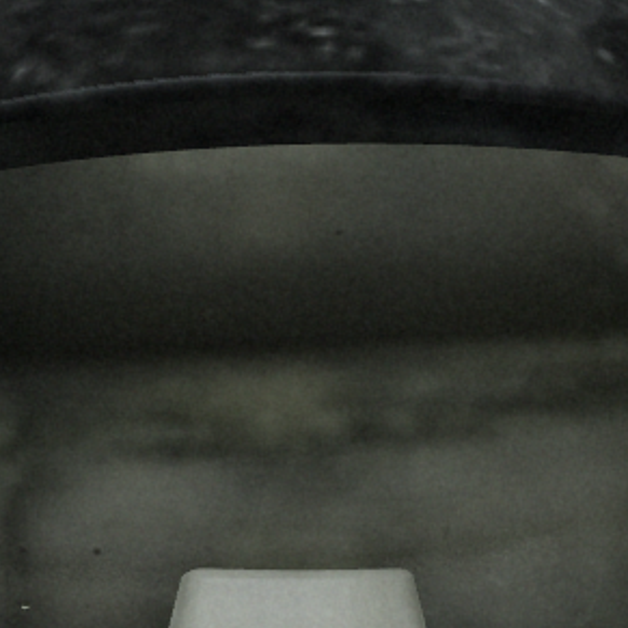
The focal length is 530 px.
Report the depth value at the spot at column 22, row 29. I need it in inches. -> 3.0 inches
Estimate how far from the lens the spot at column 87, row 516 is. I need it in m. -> 0.176 metres
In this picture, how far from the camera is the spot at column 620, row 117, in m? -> 0.079 metres
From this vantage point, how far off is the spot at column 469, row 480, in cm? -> 19.4 centimetres
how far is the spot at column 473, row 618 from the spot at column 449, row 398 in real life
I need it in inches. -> 3.4 inches
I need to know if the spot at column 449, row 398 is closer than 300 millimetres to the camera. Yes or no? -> yes
